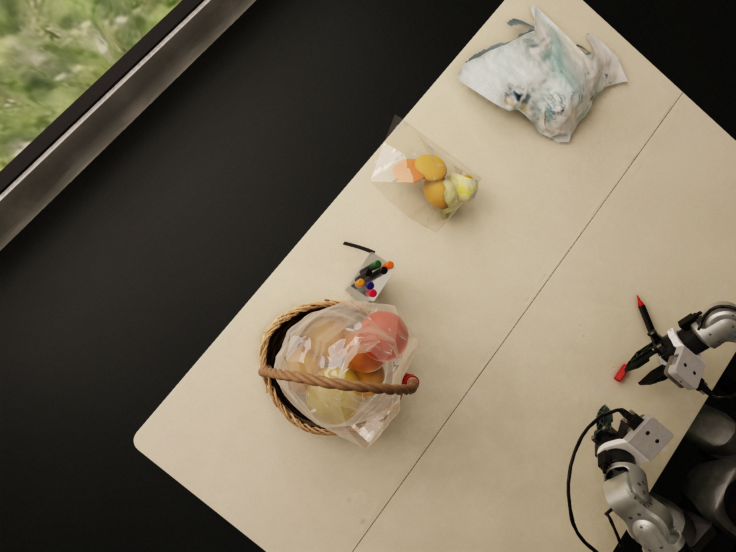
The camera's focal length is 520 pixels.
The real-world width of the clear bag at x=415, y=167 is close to 171 millimetres.
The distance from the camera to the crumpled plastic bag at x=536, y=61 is 974 millimetres.
